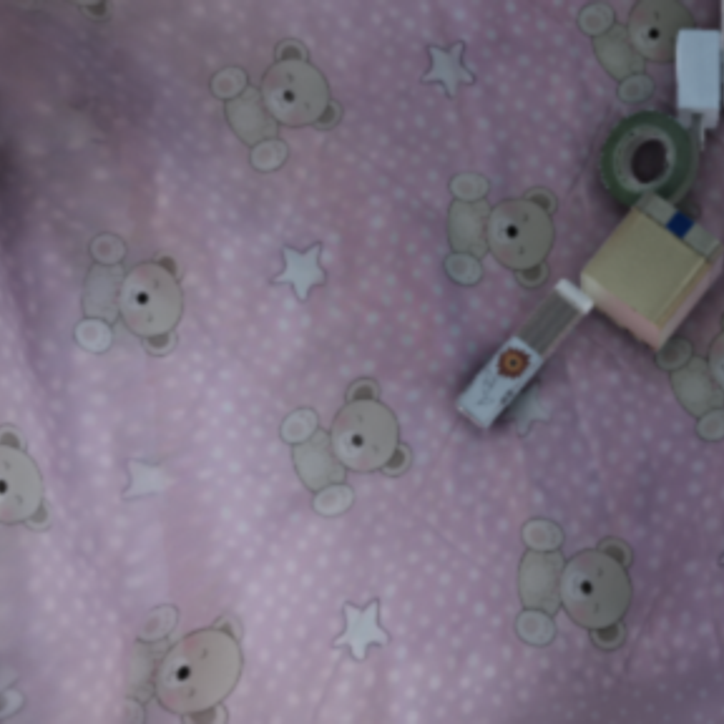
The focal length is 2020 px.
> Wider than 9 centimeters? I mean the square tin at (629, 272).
no
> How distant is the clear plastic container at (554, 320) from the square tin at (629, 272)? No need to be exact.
That's roughly 5 centimeters.
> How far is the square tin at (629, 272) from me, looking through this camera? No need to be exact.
95 centimeters.
